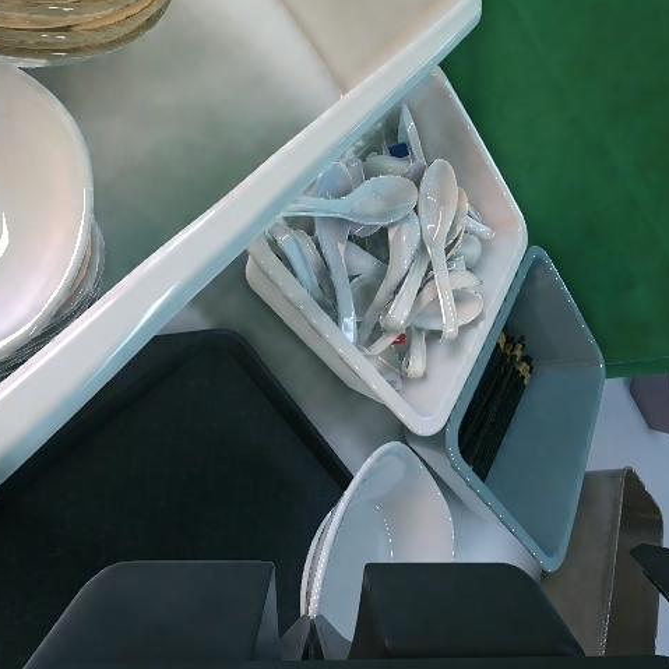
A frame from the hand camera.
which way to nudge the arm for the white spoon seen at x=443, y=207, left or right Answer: Right
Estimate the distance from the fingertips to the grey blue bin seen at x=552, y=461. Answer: Around 16.6 in
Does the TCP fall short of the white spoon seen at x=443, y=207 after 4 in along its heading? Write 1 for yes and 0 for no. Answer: 1
